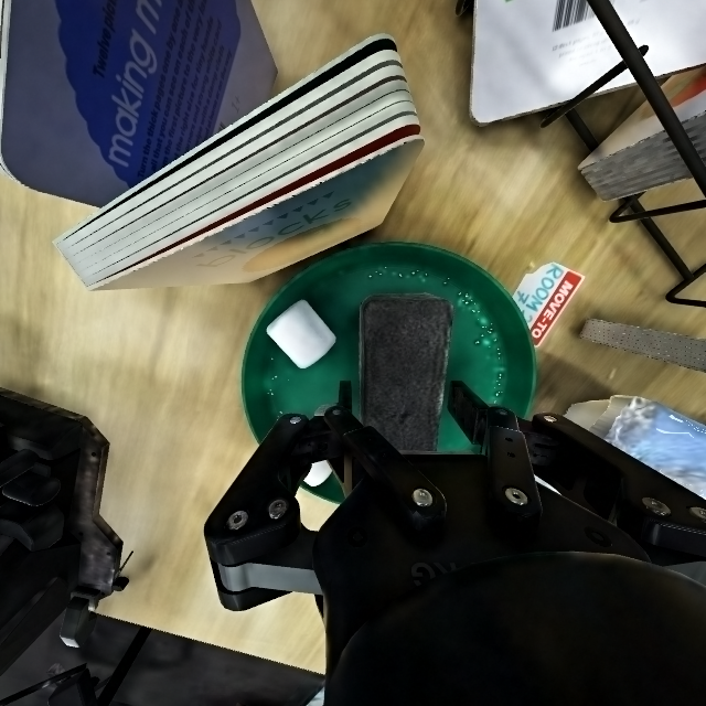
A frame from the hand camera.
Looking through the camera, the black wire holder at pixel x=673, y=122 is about 9.0 cm away.
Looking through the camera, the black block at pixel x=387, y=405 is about 14.6 cm away.
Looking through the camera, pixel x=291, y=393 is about 17.6 cm away.
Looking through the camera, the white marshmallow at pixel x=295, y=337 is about 13.5 cm away.
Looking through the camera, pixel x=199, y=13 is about 7.9 cm away.
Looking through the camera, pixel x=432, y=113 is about 13.2 cm away.
